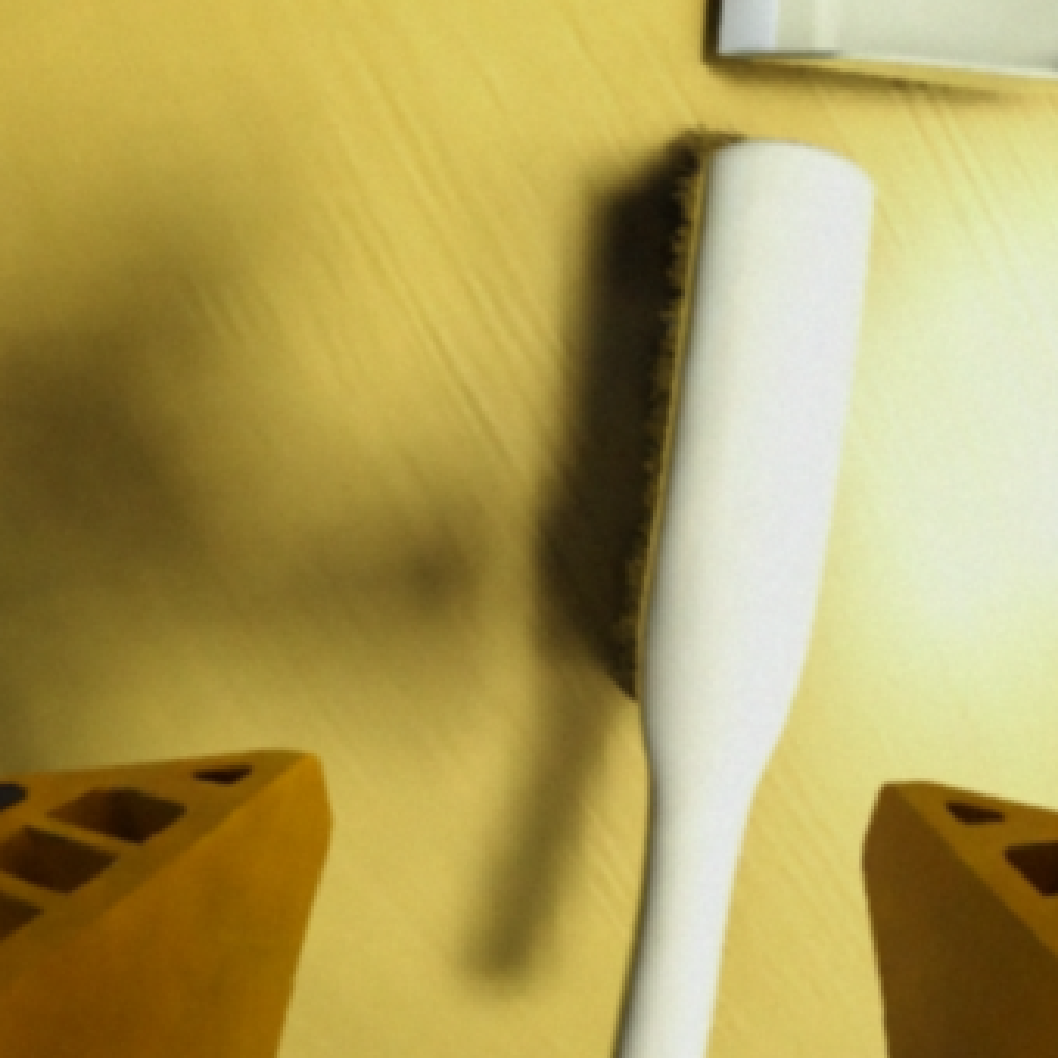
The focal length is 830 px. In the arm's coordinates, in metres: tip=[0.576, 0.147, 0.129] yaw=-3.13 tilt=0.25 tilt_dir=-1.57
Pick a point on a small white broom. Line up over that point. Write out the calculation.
Small white broom: pixel (791, 241)
Going straight down, the gripper lands at: (611, 552)
Error right in the picture ~ 0.033 m
Error up in the picture ~ 0.077 m
Picture right, in the arm's axes = (cos(yaw), sin(yaw)) = (cos(-3.13), sin(-3.13)) = (-1.000, -0.012)
Picture up, in the arm's axes = (-sin(yaw), cos(yaw)) = (0.012, -1.000)
Move = error right * picture right + error up * picture up = 0.033 * (-1.000, -0.012) + 0.077 * (0.012, -1.000) = (-0.032, -0.077) m
Target = tip + move = (0.576, 0.147) + (-0.032, -0.077) = (0.544, 0.070) m
Distance to move = sqrt((-0.032)**2 + (-0.077)**2) = 0.083 m
Lined up before the move (within 0.02 m)? 0.083 >= 0.02, so no
